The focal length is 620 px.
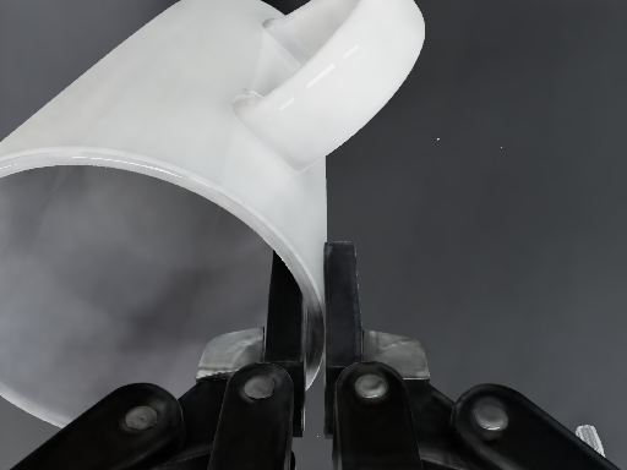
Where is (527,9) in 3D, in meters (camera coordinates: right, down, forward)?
(0.075, -0.079, 0.217)

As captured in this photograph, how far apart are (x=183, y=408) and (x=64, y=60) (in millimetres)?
180

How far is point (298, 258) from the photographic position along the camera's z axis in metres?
0.117

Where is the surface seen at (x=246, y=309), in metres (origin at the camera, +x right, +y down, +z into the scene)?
(-0.020, 0.022, 0.182)

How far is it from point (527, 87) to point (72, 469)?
0.206 metres

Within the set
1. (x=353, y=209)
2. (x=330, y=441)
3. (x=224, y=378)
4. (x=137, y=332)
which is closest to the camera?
(x=224, y=378)

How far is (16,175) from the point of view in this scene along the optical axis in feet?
0.488

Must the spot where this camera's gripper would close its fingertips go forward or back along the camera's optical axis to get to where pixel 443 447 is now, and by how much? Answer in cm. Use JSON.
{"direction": "back", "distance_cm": 4.6}

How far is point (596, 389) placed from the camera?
0.337 m

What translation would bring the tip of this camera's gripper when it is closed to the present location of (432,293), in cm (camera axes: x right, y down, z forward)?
(5.8, 1.9, 15.7)

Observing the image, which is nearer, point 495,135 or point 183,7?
point 183,7

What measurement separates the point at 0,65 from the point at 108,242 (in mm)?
103

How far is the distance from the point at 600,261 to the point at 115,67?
0.231 meters

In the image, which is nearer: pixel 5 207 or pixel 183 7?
pixel 5 207

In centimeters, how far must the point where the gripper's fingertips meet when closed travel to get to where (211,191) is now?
4.4

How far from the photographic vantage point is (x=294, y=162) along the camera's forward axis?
133mm

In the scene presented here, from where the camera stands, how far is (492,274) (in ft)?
0.957

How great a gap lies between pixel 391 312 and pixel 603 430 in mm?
156

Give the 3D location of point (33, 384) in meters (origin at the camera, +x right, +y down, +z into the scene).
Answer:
(-0.068, 0.037, 0.152)

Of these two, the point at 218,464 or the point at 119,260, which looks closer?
the point at 218,464

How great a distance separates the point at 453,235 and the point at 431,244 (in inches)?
0.42

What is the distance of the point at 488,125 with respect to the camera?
0.245 meters

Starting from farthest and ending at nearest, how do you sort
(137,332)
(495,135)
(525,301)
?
1. (525,301)
2. (495,135)
3. (137,332)

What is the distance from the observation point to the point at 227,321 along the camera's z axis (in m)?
0.181

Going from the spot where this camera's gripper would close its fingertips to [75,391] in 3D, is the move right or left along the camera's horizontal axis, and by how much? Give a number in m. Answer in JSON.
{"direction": "left", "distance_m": 0.061}

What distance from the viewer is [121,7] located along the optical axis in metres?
0.225

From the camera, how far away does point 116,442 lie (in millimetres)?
93
